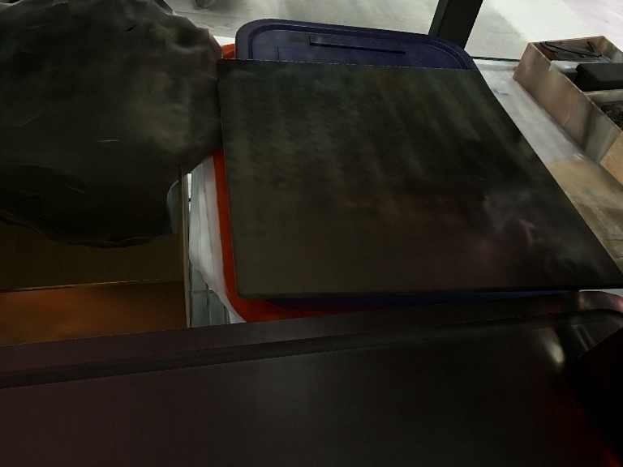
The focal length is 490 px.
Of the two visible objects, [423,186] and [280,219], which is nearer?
[280,219]

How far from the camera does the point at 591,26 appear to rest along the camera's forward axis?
1.797m

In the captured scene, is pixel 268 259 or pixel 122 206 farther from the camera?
pixel 122 206

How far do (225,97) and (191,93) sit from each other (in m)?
0.039

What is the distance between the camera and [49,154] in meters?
0.432

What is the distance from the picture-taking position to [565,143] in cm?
65.1

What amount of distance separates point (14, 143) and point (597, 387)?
50.4 cm

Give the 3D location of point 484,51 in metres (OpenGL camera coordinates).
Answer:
(0.536, 0.563, -1.522)

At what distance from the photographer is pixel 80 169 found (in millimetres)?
431

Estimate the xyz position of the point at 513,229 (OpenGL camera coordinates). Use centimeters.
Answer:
(17.4, 0.4, -42.3)

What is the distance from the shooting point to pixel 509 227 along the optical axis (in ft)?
1.389

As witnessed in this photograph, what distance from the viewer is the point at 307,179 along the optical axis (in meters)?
0.427

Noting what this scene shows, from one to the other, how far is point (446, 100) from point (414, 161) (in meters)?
0.126

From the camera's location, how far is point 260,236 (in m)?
0.376

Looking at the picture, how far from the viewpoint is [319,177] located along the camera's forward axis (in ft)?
1.412

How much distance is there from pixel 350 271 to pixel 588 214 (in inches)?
13.76

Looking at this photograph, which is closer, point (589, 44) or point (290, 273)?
point (290, 273)
